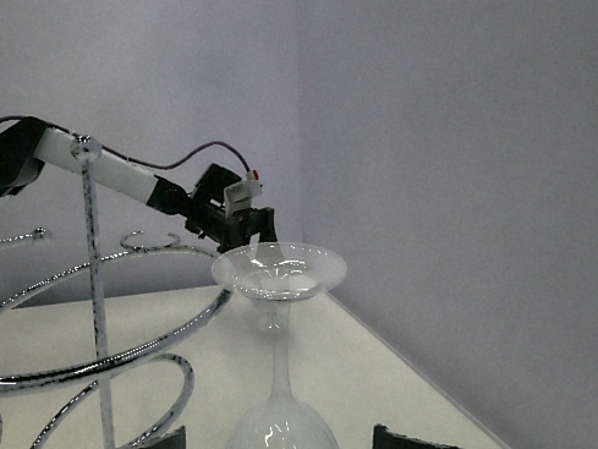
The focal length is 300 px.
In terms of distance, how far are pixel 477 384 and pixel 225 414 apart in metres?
0.300

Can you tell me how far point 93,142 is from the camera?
0.459 feet

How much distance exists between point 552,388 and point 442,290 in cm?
13.4

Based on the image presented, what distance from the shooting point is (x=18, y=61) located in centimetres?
59.0

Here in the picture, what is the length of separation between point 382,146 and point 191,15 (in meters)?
0.611

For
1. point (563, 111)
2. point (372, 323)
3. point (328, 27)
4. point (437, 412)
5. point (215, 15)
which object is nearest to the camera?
point (563, 111)

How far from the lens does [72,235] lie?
0.690 meters

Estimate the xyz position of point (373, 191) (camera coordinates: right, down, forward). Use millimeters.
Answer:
(126, -62, 544)

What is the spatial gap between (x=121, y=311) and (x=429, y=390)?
582mm

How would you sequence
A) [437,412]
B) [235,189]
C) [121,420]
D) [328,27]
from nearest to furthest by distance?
[121,420]
[437,412]
[235,189]
[328,27]

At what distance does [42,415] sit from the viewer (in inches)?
13.88

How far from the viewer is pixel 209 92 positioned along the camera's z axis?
2.454ft

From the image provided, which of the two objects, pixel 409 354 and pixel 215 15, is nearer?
pixel 409 354

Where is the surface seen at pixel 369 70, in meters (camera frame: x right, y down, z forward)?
(0.118, -0.268, 0.516)

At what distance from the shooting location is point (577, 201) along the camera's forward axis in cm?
27.9

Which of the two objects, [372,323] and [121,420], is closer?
[121,420]

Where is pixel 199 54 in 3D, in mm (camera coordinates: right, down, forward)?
(-262, -447, 724)

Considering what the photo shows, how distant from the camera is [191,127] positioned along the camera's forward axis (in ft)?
2.449

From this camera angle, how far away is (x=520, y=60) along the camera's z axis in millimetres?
301

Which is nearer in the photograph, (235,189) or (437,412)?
(437,412)

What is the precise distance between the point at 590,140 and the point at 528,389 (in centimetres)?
24.2

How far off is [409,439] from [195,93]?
2.719 feet

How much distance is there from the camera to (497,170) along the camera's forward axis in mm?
337
